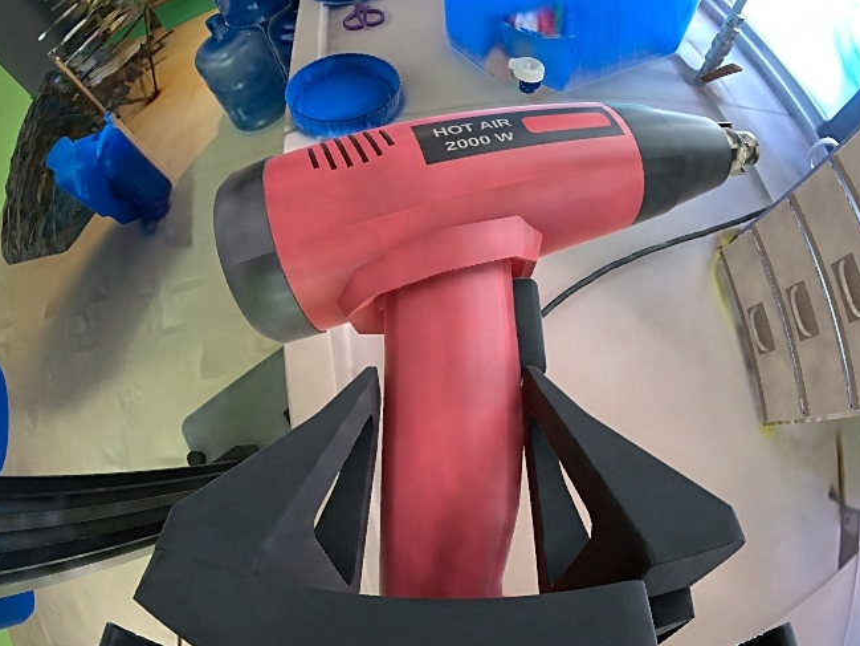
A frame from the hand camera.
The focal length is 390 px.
How should I move, left or right, to get my gripper in line with the black heat gun cord at pixel column 630, row 258?
A: left
B: right
B
How big is the gap between the gripper tips and the blue lid at pixel column 341, row 106?
A: 35 cm
B: 75 cm
A
What is the remaining forward travel for the fingers to reach the black heat gun cord at pixel column 630, row 258?
A: 56 cm
B: 19 cm
C: 11 cm
D: 32 cm
B
